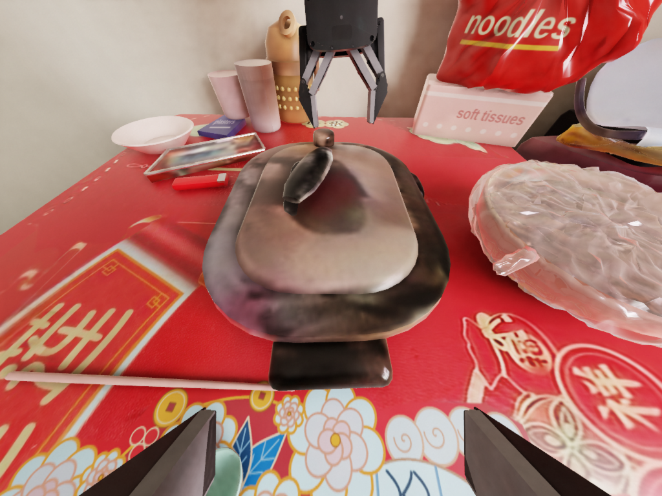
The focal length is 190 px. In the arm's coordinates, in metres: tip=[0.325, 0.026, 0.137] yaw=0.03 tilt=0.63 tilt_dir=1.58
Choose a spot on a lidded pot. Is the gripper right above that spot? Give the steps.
Lidded pot: at (320, 341)
Spot straight below the gripper: (334, 399)
Error right in the picture ≈ -0.011 m
Error up in the picture ≈ 0.030 m
Picture right, in the arm's axes = (cos(yaw), sin(yaw)) = (cos(0.03), sin(0.03)) = (1.000, 0.030)
Picture up, in the arm's axes = (-sin(yaw), cos(yaw)) = (-0.030, 1.000)
Move = error right · picture right + error up · picture up = -0.011 · (1.000, 0.030) + 0.030 · (-0.030, 1.000) = (-0.012, 0.030) m
New position = tip + move = (0.325, 0.026) + (-0.012, 0.030) = (0.313, 0.056) m
Distance to move = √((-0.012)² + 0.030²) = 0.032 m
Lined up (within 0.02 m)? 0.032 ≥ 0.02, so no
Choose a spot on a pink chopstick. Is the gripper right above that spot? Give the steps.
Pink chopstick: at (137, 380)
Spot straight below the gripper: (334, 399)
Error right in the picture ≈ -0.155 m
Error up in the picture ≈ 0.012 m
Picture right, in the arm's axes = (cos(yaw), sin(yaw)) = (cos(0.03), sin(0.03)) = (1.000, 0.030)
Picture up, in the arm's axes = (-sin(yaw), cos(yaw)) = (-0.030, 1.000)
Move = error right · picture right + error up · picture up = -0.155 · (1.000, 0.030) + 0.012 · (-0.030, 1.000) = (-0.155, 0.007) m
New position = tip + move = (0.325, 0.026) + (-0.155, 0.007) = (0.170, 0.033) m
Distance to move = √((-0.155)² + 0.007²) = 0.155 m
Lined up (within 0.02 m)? 0.155 ≥ 0.02, so no
